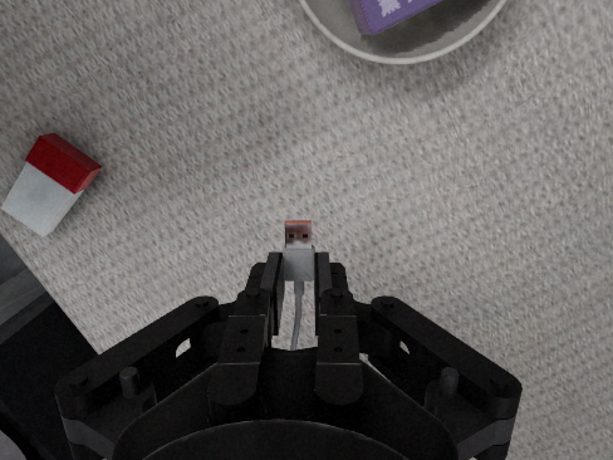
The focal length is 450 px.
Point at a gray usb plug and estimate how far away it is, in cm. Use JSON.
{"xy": [299, 273], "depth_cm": 20.4}
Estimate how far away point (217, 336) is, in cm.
16.0
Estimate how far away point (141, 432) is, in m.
0.11
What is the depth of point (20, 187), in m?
0.31
